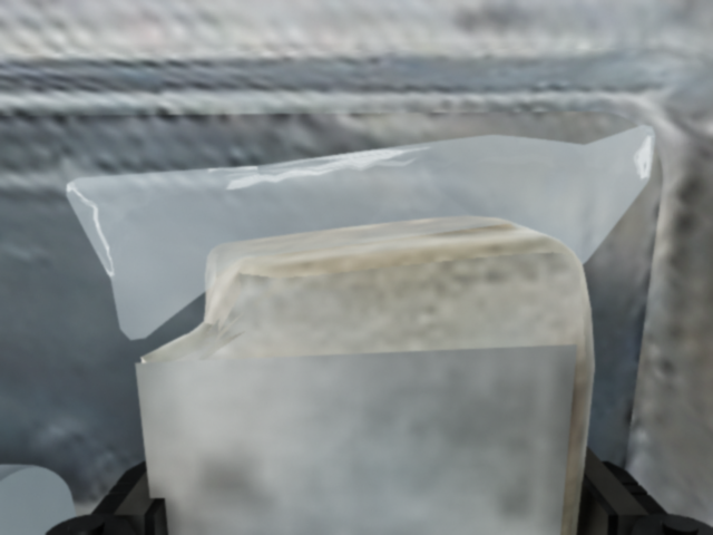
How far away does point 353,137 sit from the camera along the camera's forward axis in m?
0.143

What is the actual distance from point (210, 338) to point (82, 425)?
7.6 cm

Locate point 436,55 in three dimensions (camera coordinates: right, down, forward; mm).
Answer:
(14, -38, 123)

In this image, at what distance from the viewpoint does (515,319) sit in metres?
0.106

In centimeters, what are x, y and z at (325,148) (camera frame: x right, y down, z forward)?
(-0.6, -2.5, 14.4)

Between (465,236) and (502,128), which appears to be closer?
(465,236)

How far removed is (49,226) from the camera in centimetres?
15.0

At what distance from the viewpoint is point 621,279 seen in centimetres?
15.3

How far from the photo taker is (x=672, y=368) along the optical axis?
6.08 inches

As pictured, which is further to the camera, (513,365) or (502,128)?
(502,128)

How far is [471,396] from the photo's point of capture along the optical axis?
10.9cm

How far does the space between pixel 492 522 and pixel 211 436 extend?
0.163ft

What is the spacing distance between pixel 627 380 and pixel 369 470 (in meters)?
0.079

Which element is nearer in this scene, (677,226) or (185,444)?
(185,444)

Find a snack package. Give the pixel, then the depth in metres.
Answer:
[311, 351], 0.108 metres

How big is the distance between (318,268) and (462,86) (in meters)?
0.052

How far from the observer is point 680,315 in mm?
150

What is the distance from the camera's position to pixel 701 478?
0.154 metres
